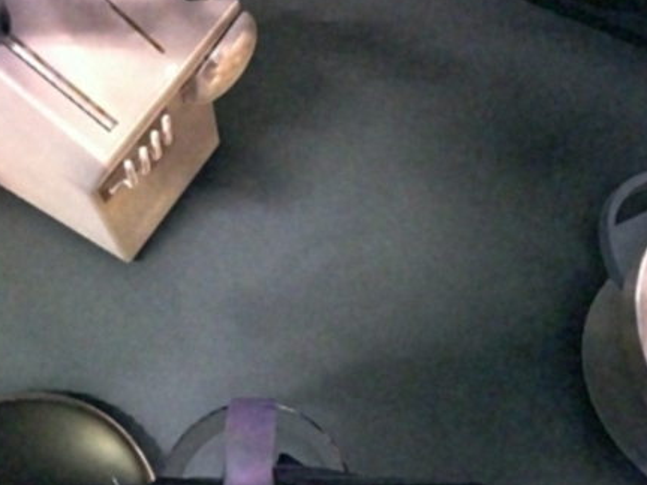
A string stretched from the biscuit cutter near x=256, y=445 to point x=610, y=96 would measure 26.6 cm.
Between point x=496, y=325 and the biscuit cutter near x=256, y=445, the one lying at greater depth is point x=496, y=325.
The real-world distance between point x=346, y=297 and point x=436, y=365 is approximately 4.6 cm.
